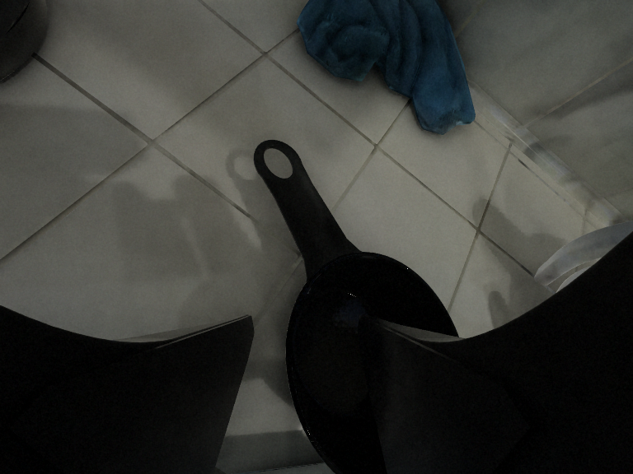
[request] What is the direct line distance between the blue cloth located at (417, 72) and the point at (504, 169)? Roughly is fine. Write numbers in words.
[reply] Five inches
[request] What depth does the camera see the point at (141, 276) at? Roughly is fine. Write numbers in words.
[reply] Six inches
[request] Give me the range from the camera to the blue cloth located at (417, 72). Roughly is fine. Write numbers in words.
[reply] Nine inches
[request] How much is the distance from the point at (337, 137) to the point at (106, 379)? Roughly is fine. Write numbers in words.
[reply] Eight inches
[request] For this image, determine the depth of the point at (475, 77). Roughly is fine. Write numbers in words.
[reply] Ten inches
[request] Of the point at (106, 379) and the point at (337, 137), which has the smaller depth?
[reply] The point at (106, 379)
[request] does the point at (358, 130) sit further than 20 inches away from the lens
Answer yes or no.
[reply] No
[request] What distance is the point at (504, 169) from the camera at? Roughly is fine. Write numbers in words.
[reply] Ten inches
